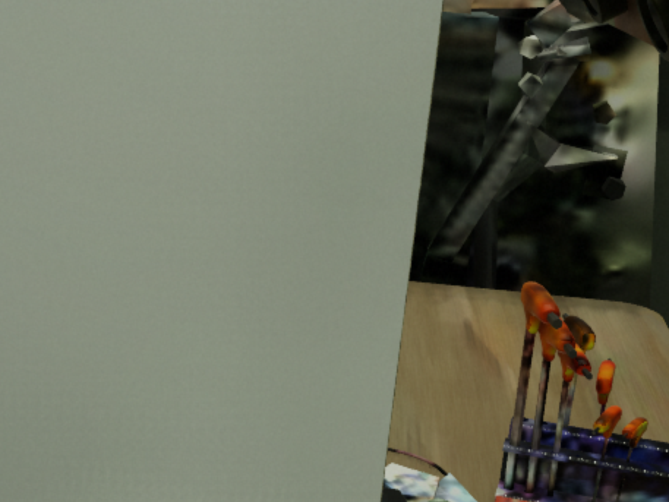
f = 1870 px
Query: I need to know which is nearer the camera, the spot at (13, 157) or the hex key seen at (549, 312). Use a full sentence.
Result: Between the spot at (13, 157) and the hex key seen at (549, 312), the lens is nearest to the spot at (13, 157).
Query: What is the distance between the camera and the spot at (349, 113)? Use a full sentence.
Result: The range from the camera to the spot at (349, 113) is 40.2 centimetres.
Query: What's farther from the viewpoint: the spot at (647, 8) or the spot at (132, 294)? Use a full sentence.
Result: Between the spot at (132, 294) and the spot at (647, 8), the one that lies farther from the camera is the spot at (647, 8).
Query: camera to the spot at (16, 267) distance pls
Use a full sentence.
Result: From the viewpoint of this photo, the spot at (16, 267) is 41.2 centimetres away.
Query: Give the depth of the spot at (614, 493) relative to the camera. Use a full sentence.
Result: The spot at (614, 493) has a depth from the camera of 193.2 centimetres.
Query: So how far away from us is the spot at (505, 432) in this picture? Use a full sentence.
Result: From the lens, the spot at (505, 432) is about 218.8 centimetres away.
